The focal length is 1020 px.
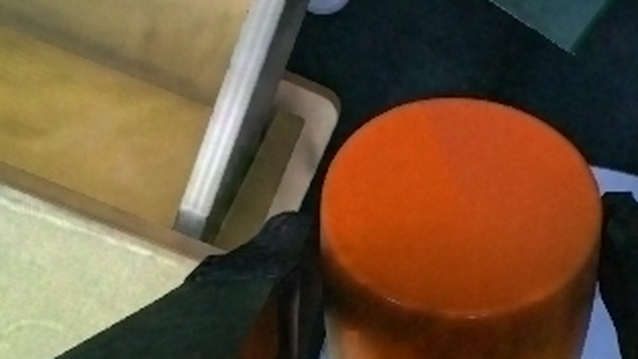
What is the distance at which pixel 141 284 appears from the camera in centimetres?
19.3

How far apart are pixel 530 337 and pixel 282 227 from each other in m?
0.039

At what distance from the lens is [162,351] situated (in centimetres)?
10.0

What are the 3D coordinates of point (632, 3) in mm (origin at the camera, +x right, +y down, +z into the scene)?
(84, -47, 267)

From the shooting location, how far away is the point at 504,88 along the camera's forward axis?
0.282 metres

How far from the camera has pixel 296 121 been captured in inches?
11.05

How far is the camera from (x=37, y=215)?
0.190m

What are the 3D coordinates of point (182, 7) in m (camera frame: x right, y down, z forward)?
(-0.035, -0.045, 0.272)

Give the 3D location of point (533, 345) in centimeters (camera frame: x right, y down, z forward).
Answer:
(2.6, 2.0, 12.3)

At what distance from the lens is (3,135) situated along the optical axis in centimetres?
23.0

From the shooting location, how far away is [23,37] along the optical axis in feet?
0.916

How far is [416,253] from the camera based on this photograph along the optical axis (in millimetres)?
120

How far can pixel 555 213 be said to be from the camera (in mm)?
123

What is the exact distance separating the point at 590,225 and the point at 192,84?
0.576 feet
